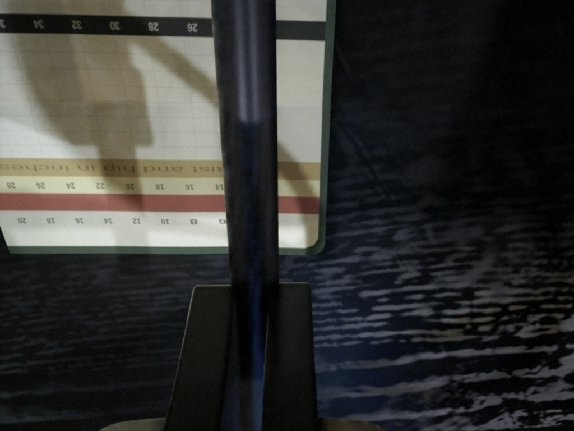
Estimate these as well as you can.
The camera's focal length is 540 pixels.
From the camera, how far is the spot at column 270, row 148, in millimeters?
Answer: 76 mm
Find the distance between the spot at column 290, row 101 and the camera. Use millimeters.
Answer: 137 mm
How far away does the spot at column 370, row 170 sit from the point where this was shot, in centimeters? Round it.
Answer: 15 cm
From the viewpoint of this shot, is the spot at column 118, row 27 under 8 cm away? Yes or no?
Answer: no
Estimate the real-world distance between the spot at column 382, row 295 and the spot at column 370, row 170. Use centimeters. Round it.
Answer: 5 cm
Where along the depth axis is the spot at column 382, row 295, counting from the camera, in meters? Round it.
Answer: 0.18 m
